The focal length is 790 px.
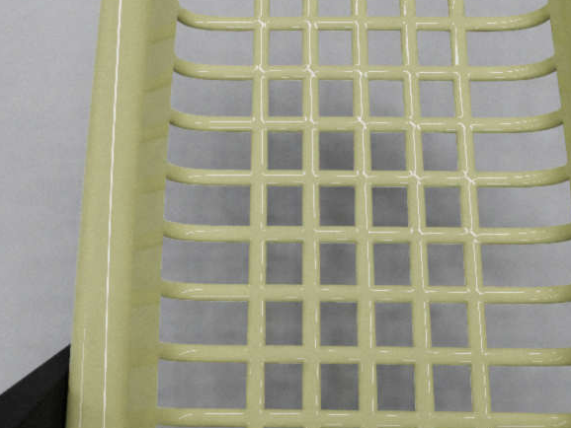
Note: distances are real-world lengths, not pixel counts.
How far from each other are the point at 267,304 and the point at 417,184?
0.240 ft

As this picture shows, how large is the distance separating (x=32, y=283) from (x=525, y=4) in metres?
0.15

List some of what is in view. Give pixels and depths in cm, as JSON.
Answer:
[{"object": "soap dish", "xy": [140, 89], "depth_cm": 12.1}]

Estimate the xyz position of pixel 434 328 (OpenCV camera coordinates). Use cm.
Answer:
(3.6, 2.8, 19.5)

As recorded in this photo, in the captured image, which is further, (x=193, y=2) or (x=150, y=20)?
(x=193, y=2)

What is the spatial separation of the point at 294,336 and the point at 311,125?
0.07m

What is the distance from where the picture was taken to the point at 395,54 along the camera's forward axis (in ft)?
0.70

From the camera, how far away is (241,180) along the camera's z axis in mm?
132

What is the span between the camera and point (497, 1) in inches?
8.68

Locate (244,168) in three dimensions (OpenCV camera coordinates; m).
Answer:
(-0.011, -0.012, 0.204)

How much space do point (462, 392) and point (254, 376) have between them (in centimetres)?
8.4

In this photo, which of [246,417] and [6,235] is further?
[6,235]

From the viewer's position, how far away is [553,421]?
0.398ft

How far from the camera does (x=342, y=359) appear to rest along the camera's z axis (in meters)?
0.12

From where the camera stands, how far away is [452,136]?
0.21 metres

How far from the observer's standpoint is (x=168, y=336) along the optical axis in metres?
0.19

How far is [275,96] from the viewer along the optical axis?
21.0cm

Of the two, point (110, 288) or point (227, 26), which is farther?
point (227, 26)
